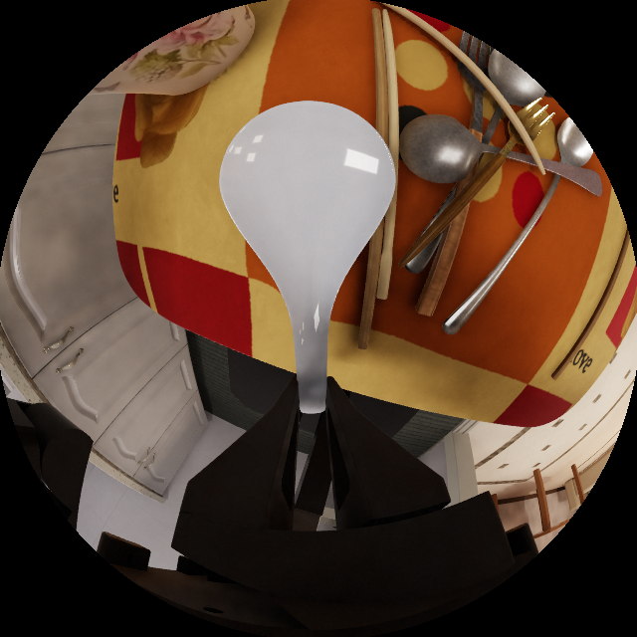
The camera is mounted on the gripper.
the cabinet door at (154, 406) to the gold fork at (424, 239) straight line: 111 centimetres
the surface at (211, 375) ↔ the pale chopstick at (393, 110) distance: 136 centimetres
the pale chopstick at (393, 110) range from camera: 8 centimetres
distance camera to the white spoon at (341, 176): 7 centimetres
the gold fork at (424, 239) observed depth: 10 centimetres
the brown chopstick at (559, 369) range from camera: 11 centimetres
